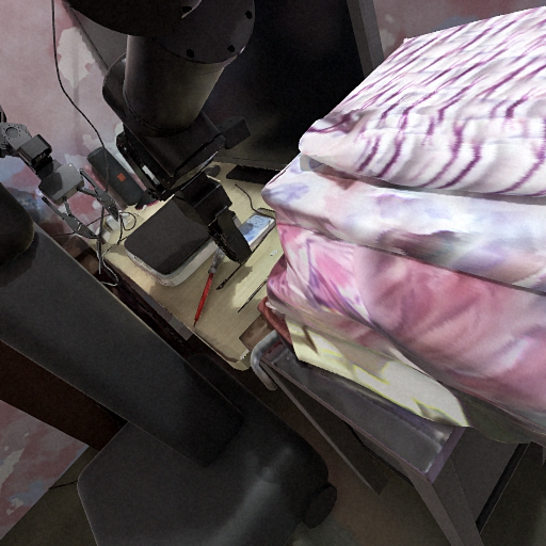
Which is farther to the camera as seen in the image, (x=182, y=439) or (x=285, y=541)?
(x=285, y=541)

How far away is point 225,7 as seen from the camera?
0.252m

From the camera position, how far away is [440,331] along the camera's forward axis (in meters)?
0.262

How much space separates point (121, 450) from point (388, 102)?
0.961 meters

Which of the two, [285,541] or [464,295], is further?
[285,541]

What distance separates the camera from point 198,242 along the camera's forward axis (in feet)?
2.456

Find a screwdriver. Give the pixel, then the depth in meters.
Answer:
[217, 261], 0.715 meters

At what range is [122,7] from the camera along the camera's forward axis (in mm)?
184

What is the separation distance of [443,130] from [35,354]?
56.4 centimetres

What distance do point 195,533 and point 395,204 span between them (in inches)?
28.73

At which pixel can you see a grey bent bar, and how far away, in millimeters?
(274, 336), 464 millimeters

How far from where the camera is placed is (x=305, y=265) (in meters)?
0.374

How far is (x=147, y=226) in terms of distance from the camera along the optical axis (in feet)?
2.985

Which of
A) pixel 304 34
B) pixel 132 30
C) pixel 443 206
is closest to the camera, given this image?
pixel 132 30

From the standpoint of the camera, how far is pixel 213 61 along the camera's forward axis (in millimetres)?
250

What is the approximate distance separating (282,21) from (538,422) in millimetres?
543

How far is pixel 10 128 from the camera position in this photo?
725mm

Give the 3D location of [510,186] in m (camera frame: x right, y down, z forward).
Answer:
(0.159, -0.058, 0.253)

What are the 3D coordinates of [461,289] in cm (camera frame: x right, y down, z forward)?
(12.9, 1.1, 26.0)
